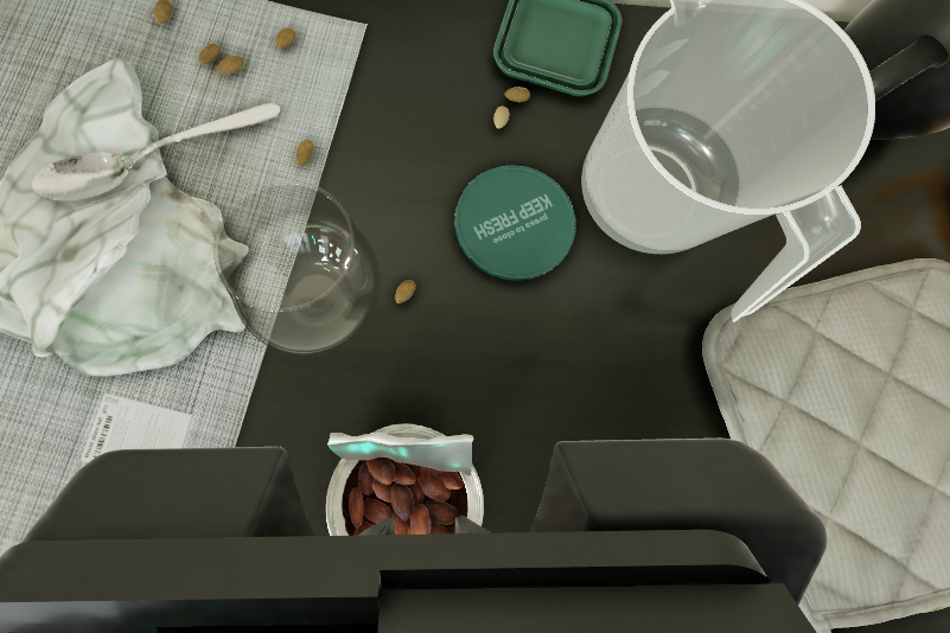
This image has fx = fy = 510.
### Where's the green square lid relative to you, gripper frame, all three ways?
109 millimetres right; 145 millimetres up; 363 millimetres forward.

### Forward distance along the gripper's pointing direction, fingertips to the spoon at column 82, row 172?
259 millimetres.

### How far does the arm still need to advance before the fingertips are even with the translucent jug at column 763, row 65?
245 millimetres.

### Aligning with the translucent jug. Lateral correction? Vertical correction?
212 millimetres right; 118 millimetres up.

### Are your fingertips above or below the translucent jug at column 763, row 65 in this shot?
Below.

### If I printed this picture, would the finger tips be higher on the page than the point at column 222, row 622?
Yes.

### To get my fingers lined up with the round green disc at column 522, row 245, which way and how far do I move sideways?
74 millimetres right.

